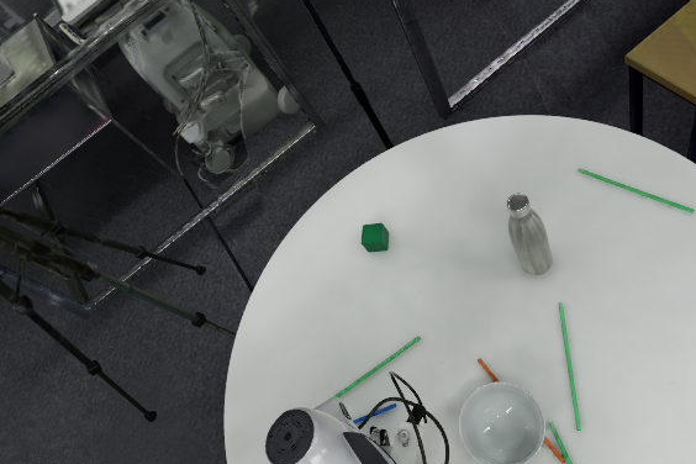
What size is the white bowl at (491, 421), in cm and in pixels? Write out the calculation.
Actual size ≈ 15.3 cm
Opposite edges: (470, 394), (533, 457)
Apparent size = sqrt((533 - 470)^2 + (457 - 394)^2) = 89 px
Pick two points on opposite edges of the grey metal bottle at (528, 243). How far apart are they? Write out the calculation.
Actual size ≈ 6.8 cm
Opposite edges: (513, 249), (547, 237)
Apparent size = sqrt((547 - 513)^2 + (249 - 237)^2) = 36 px
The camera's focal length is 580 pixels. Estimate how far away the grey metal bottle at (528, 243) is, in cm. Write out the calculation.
Distance = focal length * actual size / apparent size = 580 * 6.8 / 36 = 109.6 cm
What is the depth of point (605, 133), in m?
1.306
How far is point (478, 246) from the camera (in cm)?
129.3
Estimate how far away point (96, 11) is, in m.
2.059
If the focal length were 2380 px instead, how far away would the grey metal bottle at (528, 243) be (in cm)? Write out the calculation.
Distance = focal length * actual size / apparent size = 2380 * 6.8 / 36 = 449.6 cm
